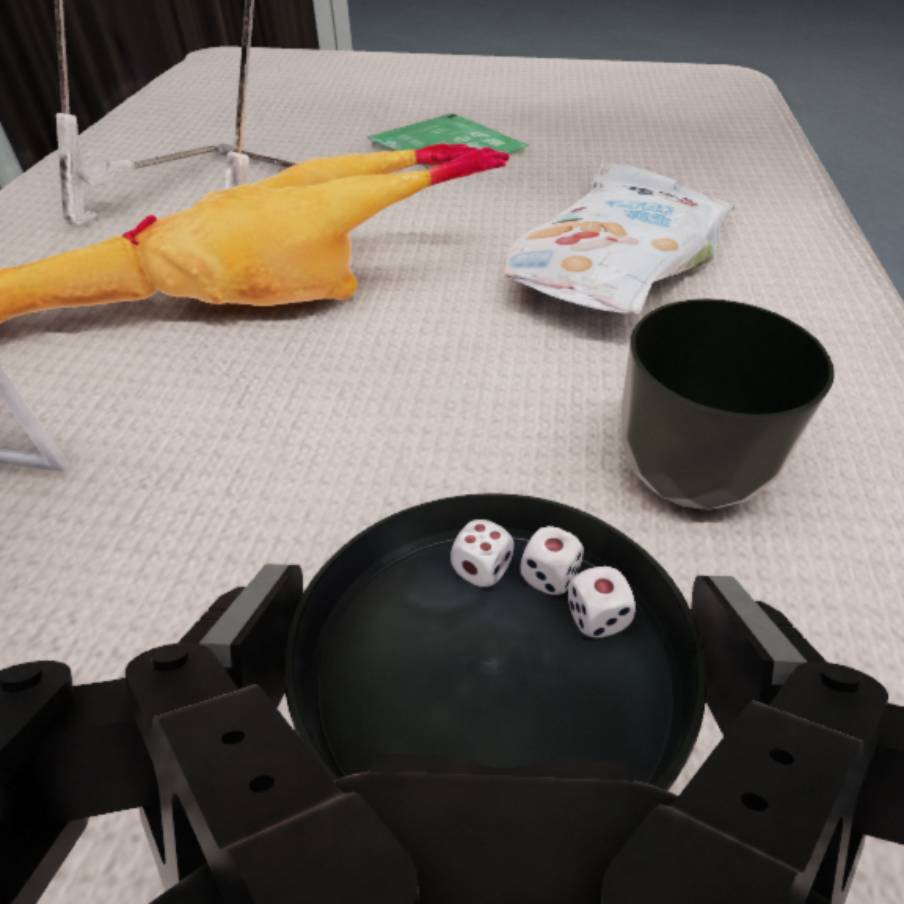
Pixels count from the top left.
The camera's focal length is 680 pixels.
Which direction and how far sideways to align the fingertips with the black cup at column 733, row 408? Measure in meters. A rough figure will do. right 0.11 m
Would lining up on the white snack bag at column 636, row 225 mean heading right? yes
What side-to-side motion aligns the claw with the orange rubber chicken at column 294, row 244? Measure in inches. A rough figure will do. left 4 in
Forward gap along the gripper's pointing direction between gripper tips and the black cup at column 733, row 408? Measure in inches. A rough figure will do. about 7 in
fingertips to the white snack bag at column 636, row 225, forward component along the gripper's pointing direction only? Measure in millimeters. about 281 mm
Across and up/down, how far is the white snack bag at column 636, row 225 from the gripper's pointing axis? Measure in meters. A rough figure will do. right 0.08 m and up 0.11 m
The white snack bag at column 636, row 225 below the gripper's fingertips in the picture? no
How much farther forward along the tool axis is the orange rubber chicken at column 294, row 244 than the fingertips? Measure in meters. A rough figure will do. about 0.23 m
